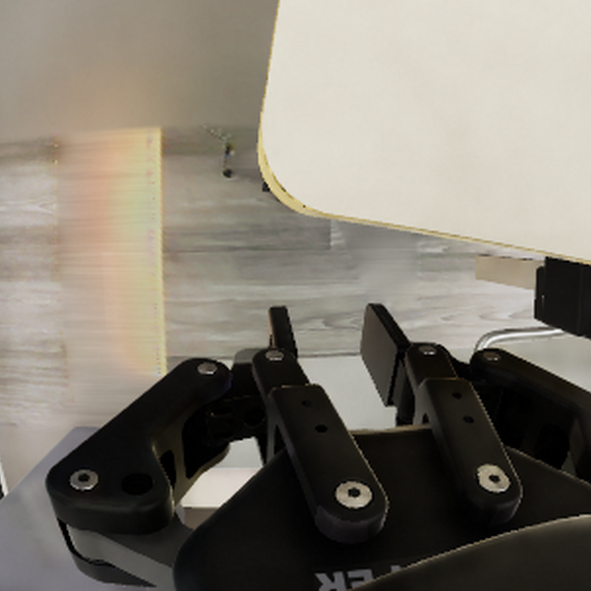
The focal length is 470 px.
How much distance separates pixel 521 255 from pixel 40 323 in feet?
3.90

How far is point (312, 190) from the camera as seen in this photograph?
0.320ft

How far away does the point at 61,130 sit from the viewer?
934mm

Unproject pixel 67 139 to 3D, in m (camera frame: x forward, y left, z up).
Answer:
(0.939, 0.519, 0.350)

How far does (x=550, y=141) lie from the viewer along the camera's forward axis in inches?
4.00

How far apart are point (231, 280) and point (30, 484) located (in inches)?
23.85

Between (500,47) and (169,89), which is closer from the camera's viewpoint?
(500,47)

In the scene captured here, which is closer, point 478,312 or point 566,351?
point 566,351

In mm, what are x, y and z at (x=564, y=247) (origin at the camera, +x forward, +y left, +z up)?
(106, -69, 11)

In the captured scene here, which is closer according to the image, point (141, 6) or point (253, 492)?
point (253, 492)

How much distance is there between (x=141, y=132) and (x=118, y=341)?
480 millimetres

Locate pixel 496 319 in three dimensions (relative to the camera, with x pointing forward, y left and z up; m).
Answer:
(1.110, -0.504, -0.068)

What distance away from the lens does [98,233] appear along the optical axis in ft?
3.22

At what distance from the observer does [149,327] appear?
102.7 centimetres

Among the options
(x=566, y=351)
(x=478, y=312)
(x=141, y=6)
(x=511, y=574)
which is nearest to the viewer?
(x=511, y=574)

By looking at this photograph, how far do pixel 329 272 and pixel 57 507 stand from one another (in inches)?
38.86

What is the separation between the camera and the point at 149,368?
1.04 metres

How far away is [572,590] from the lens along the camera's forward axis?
0.105 feet

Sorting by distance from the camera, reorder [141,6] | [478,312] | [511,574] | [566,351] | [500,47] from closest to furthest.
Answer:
[511,574]
[500,47]
[566,351]
[141,6]
[478,312]

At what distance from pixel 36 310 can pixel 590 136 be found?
1.13 metres

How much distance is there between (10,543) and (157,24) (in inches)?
42.53

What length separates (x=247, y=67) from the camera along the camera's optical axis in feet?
3.14

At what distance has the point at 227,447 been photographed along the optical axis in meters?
0.12
